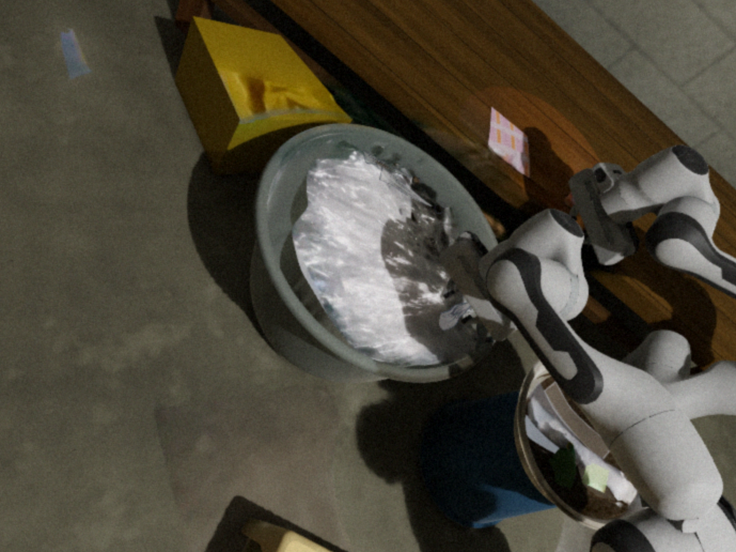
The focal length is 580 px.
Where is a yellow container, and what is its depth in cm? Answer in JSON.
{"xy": [270, 92], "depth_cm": 125.7}
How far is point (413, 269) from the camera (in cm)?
119.7
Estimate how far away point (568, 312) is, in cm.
91.6
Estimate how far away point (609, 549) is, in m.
0.707
